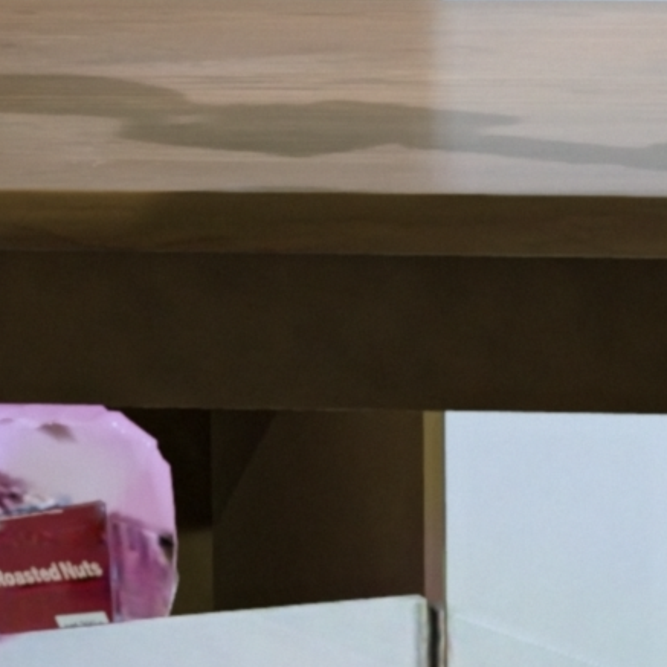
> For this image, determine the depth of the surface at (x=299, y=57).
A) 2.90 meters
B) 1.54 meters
A
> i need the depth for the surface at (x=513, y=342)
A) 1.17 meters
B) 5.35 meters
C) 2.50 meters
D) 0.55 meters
C
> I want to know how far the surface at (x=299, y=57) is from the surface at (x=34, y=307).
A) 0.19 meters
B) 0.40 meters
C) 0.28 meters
B
